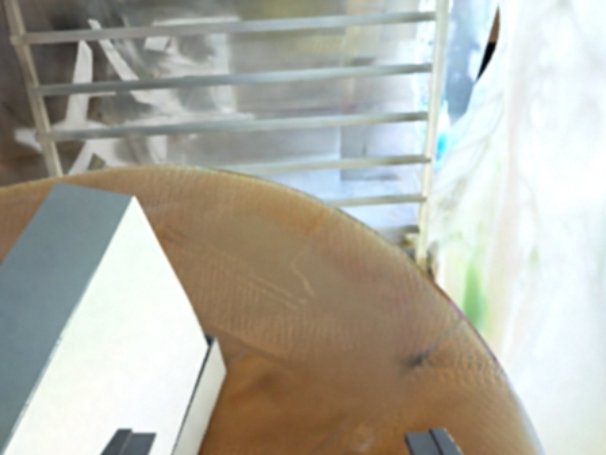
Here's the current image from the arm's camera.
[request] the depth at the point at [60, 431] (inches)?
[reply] approx. 14.6 in
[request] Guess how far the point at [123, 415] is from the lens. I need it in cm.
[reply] approx. 44.1 cm
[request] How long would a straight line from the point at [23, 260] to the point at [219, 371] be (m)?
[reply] approx. 0.275 m
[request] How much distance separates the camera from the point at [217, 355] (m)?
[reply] approx. 0.604 m
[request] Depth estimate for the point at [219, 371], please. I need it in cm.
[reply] approx. 62.5 cm
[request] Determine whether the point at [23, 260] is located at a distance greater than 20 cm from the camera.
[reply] yes
